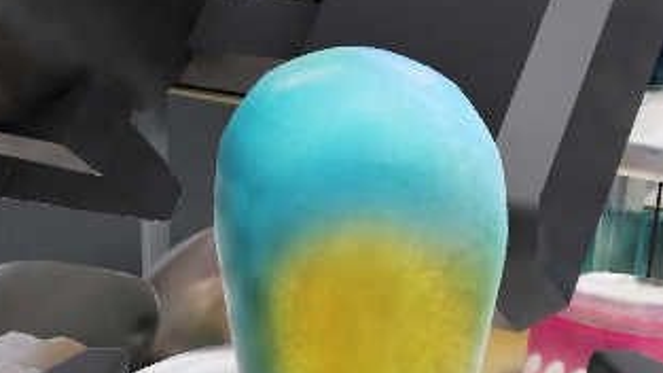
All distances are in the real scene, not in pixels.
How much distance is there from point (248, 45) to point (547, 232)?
5.6 cm

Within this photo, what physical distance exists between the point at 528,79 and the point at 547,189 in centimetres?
1.4

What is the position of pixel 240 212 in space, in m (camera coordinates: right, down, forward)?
(-0.008, 0.002, 0.096)

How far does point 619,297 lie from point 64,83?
0.468 m

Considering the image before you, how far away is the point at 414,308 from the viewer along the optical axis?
9.6 centimetres

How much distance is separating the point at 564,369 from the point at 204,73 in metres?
0.424

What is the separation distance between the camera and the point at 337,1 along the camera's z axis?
0.164 m

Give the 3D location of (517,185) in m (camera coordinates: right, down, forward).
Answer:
(0.023, 0.000, 0.142)

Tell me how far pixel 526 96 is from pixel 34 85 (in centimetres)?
7.3

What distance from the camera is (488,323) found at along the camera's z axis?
0.349 feet

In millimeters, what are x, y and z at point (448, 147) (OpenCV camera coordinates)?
(9, -3, 94)

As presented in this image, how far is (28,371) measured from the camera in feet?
2.517

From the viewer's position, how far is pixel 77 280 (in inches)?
45.38

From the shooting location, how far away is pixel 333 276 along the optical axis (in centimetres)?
9.4

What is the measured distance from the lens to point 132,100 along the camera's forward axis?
180 mm

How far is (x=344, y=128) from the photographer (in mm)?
91

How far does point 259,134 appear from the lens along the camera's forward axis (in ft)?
0.309
